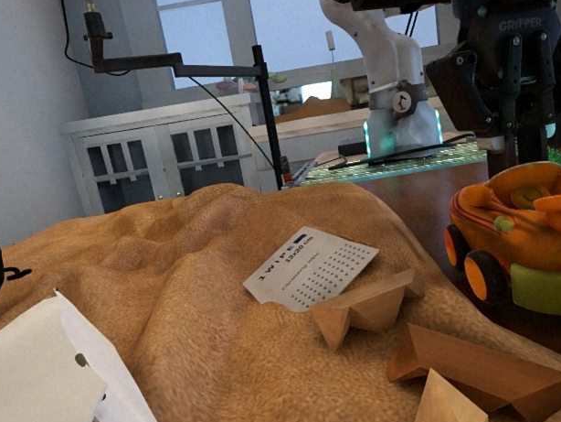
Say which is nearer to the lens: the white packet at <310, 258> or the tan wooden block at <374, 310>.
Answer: tan wooden block
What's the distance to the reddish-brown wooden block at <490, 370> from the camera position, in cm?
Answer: 13.7
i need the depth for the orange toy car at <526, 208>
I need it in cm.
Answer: 21.7
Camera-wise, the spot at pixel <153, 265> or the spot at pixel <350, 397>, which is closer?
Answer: spot at pixel <350, 397>
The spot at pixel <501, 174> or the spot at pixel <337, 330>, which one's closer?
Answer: spot at pixel <337, 330>
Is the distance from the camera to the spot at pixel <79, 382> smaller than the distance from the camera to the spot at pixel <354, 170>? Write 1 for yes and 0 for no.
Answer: 1
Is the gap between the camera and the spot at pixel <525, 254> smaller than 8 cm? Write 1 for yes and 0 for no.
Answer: 0
